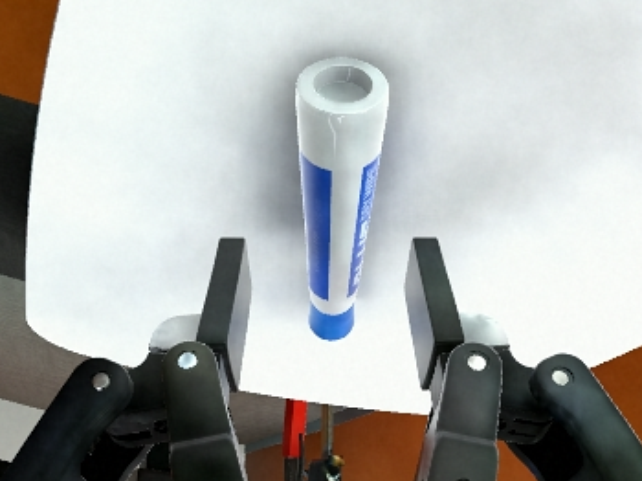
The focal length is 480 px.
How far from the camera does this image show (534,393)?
92 millimetres

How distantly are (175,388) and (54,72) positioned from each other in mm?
75

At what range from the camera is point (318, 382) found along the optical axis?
29.9 cm

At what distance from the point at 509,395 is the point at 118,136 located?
4.39 inches

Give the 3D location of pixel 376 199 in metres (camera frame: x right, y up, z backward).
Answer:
(0.016, 0.012, -0.138)

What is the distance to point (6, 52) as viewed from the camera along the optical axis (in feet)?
2.46

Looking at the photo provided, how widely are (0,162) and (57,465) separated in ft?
4.05

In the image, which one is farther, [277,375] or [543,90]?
[277,375]

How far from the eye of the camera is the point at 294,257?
16.5 centimetres

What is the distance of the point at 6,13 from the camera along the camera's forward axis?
2.229 feet

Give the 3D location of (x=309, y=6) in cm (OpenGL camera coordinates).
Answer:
(-0.2, 4.5, -8.5)

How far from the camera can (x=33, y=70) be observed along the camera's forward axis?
0.80 metres

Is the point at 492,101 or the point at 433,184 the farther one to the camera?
the point at 433,184

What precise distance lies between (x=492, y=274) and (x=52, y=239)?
0.541ft

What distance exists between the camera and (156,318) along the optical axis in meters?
0.21

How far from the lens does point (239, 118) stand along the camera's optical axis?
0.11m

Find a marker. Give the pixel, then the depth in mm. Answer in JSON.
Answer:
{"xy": [329, 94], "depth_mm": 94}

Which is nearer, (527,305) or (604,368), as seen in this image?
(527,305)
